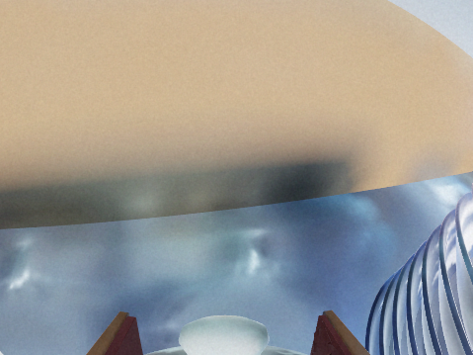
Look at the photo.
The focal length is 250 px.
fingertip closer (the surface at column 436, row 232 or the surface at column 409, row 293): the surface at column 409, row 293
finger-to-surface at column 379, row 310 gap: 145 millimeters
